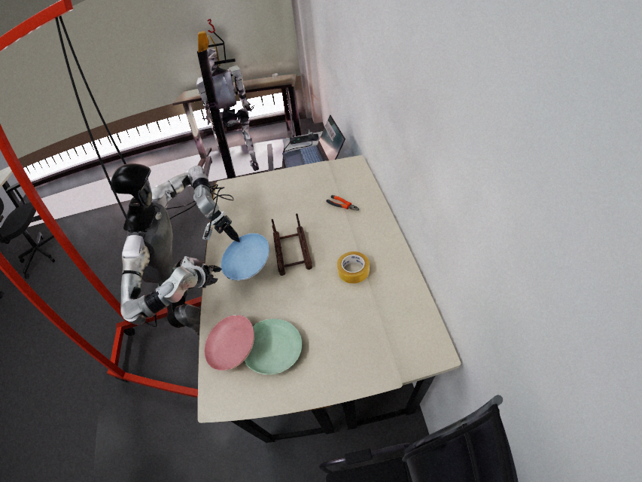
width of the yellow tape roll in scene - 0.11 meters
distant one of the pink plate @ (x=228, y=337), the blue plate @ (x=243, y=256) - the blue plate
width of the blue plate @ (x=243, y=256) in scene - 0.19 meters
